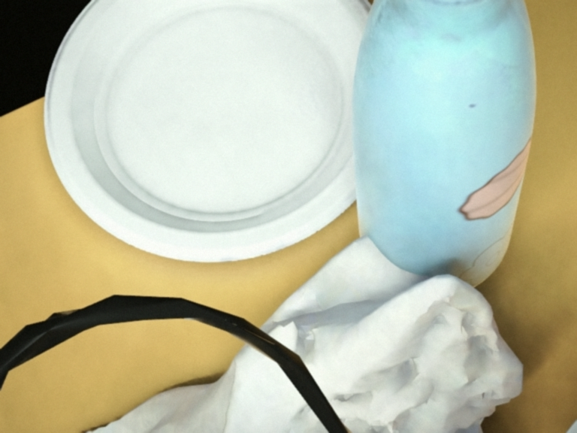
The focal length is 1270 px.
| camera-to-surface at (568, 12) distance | 62.9 cm |
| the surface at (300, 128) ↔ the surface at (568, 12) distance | 14.6 cm |
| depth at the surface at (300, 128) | 61.6 cm |
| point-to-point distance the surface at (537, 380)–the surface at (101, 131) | 24.0 cm |
